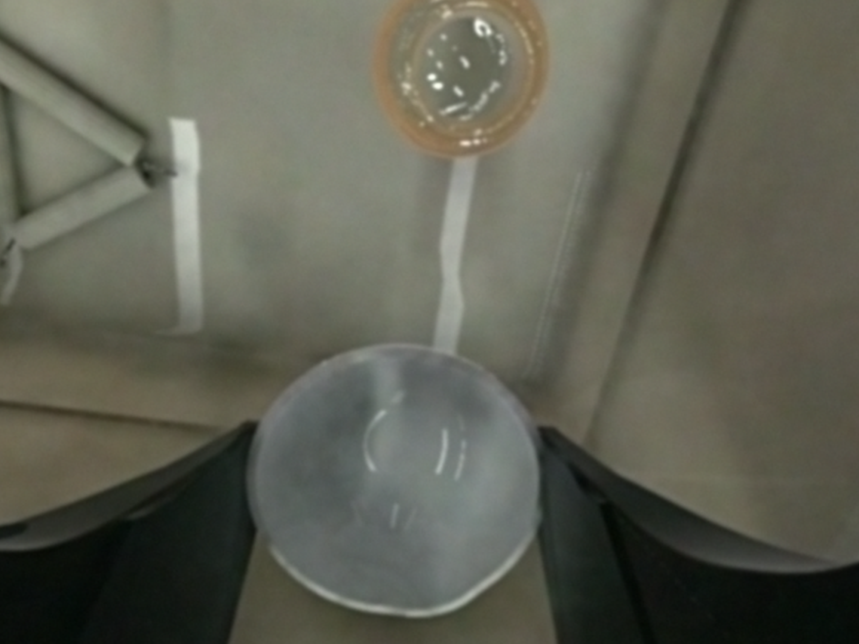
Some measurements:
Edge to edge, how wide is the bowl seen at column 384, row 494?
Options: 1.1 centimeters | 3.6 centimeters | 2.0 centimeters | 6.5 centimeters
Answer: 6.5 centimeters
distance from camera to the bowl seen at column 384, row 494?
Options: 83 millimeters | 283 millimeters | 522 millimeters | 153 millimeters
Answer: 153 millimeters
